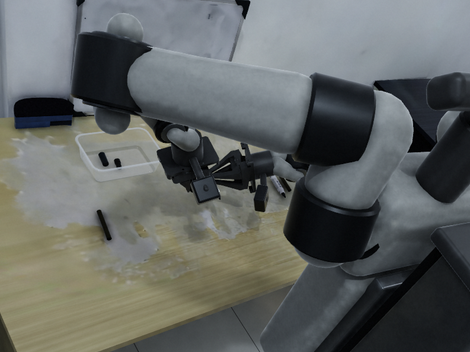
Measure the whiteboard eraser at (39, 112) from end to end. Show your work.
Real size: about 12.4 cm
Endpoints: (13, 114), (73, 110)
Apparent size = sqrt((73 - 13)^2 + (114 - 110)^2) = 60 px
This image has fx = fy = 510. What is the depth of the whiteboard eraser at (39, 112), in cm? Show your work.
Distance = focal length * real size / apparent size = 510 * 12.4 / 60 = 105.4 cm
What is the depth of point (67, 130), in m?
1.150
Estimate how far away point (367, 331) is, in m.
0.696
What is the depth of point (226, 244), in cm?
110.0
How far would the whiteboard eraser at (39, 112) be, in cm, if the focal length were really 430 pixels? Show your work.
Distance = focal length * real size / apparent size = 430 * 12.4 / 60 = 88.9 cm
